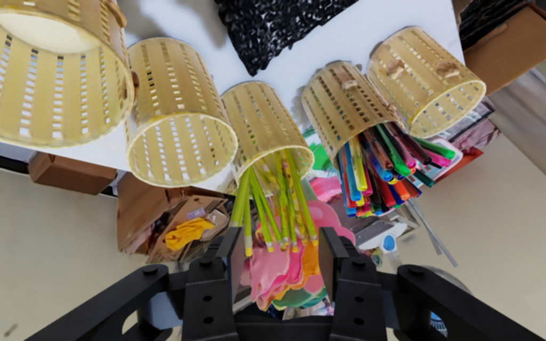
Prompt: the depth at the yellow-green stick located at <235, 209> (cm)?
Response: Approximately 26.2 centimetres

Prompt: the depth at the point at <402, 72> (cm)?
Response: Approximately 31.5 centimetres

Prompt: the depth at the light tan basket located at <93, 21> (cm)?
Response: Approximately 14.4 centimetres

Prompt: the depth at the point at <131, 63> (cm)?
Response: Approximately 23.2 centimetres

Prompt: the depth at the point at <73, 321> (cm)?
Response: Approximately 7.8 centimetres

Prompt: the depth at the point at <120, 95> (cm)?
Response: Approximately 18.9 centimetres

